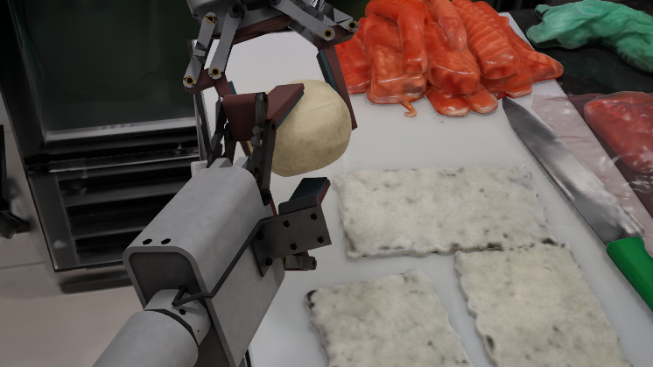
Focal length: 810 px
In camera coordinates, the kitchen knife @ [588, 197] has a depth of 78.0 cm.
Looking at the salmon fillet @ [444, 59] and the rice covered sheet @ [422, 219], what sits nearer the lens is the rice covered sheet.
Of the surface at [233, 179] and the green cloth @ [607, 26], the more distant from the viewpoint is the green cloth @ [607, 26].
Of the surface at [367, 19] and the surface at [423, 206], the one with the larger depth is the surface at [367, 19].
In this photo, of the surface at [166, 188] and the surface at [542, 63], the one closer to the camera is the surface at [542, 63].
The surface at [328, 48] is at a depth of 57.5 cm.
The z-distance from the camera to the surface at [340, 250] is 73.0 cm.
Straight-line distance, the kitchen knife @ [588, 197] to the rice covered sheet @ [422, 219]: 16.7 cm.
